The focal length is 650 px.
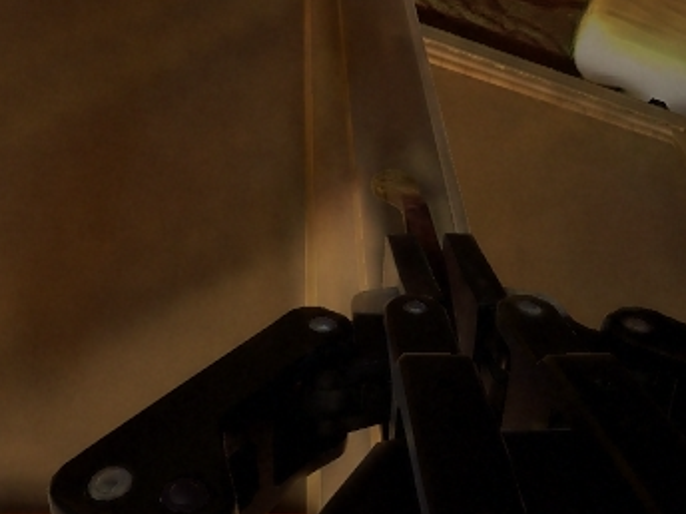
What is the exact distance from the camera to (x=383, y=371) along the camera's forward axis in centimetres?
12.0

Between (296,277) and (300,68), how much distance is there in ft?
0.387

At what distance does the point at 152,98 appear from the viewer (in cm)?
25.8

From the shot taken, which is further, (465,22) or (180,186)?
(465,22)

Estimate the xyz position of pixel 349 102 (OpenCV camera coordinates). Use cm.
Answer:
(0.3, -6.0, 24.9)

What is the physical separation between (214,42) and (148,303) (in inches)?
5.81

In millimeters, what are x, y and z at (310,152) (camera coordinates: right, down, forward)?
(-12, -39, 239)

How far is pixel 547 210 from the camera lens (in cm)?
49.6

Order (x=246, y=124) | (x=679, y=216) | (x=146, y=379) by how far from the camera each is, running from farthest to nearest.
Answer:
(x=679, y=216), (x=246, y=124), (x=146, y=379)

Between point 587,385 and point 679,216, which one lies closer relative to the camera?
point 587,385

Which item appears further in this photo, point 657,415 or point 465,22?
point 465,22

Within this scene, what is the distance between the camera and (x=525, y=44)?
784mm

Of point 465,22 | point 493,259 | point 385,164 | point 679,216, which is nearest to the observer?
point 385,164

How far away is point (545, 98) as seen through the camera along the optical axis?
619 millimetres

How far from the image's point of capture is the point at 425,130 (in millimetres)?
240

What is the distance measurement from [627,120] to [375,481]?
2.129 ft

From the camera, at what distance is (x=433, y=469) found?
3.14 inches

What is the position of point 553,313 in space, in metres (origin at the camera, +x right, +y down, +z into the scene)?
(0.040, 0.011, 0.124)

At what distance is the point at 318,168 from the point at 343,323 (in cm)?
12.1

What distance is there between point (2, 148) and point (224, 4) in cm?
13.4

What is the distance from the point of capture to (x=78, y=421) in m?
0.167

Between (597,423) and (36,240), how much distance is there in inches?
7.01

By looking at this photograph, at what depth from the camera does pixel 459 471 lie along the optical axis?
8.0 centimetres
